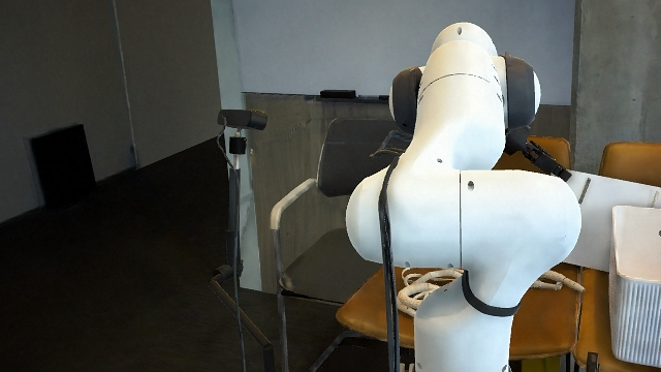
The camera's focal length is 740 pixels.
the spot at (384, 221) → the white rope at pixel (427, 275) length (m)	0.89
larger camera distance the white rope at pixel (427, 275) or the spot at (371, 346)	spot at (371, 346)
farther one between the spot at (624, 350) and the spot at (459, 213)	spot at (624, 350)
